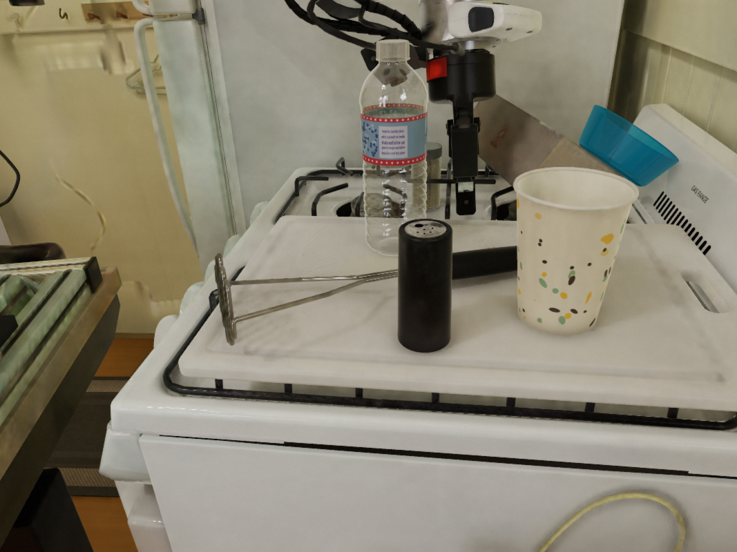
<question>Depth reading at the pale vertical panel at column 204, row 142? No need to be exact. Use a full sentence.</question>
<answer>Relative to the camera, the pale vertical panel at column 204, row 142 sits at a depth of 39 inches.</answer>
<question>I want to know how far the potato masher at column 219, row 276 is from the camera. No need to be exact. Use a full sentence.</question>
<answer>Seen from the camera, the potato masher at column 219, row 276 lies at a depth of 18 inches.</answer>
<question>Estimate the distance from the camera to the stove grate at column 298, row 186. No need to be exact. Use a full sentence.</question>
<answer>Relative to the camera, the stove grate at column 298, row 186 sits at a depth of 33 inches.</answer>
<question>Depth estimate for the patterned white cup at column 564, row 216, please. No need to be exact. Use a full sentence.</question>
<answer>As far as I can tell, the patterned white cup at column 564, row 216 is 15 inches from the camera.</answer>
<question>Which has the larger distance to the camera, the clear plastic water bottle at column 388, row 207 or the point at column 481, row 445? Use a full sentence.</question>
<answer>In this photo, of the clear plastic water bottle at column 388, row 207 and the point at column 481, row 445, the more distant one is the clear plastic water bottle at column 388, row 207.</answer>
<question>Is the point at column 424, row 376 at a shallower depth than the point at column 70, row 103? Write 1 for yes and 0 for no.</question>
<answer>1</answer>
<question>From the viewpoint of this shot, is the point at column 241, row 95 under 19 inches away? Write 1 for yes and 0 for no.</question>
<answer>0</answer>
